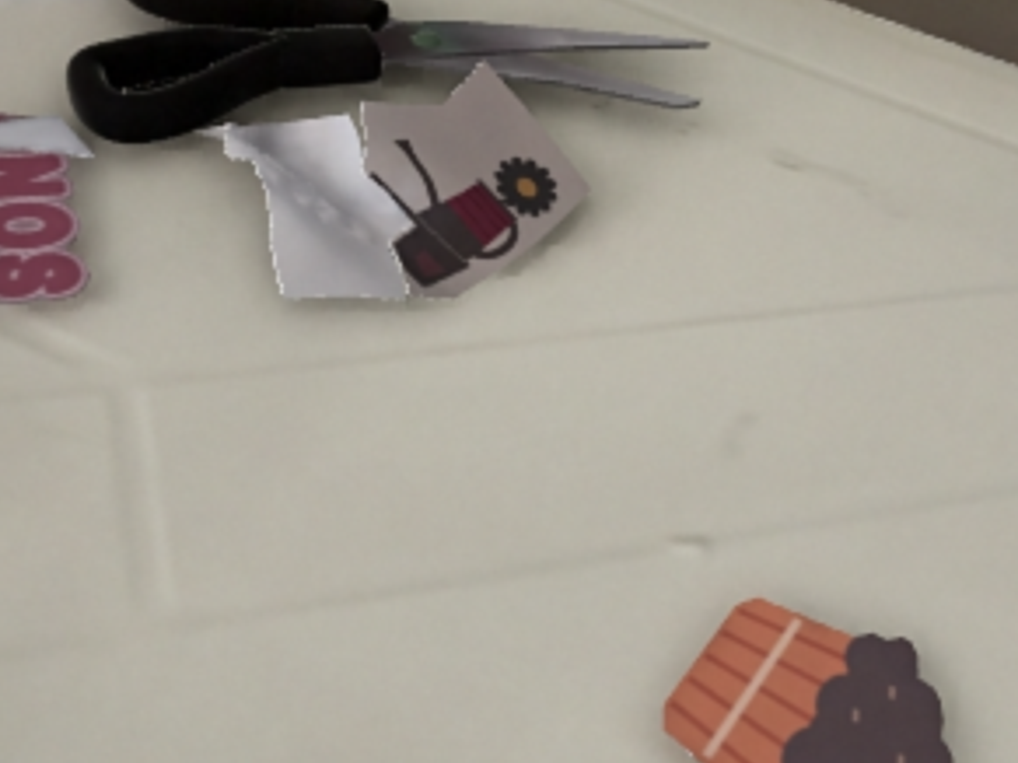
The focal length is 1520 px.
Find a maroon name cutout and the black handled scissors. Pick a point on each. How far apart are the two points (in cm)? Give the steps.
Maroon name cutout: at (15, 194), depth ≈ 31.7 cm
Black handled scissors: at (271, 40), depth ≈ 35.8 cm
Gap in the image plane ≈ 5.8 cm
Depth gap = 35.8 - 31.7 = 4.1 cm
Distance = √(gap in the image plane² + depth gap²) = √(5.8² + 4.1²) = 7.1 cm
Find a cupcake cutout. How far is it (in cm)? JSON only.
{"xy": [806, 694], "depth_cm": 25.3}
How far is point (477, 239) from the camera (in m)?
0.328
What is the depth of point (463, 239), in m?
0.327
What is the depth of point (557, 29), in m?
0.389
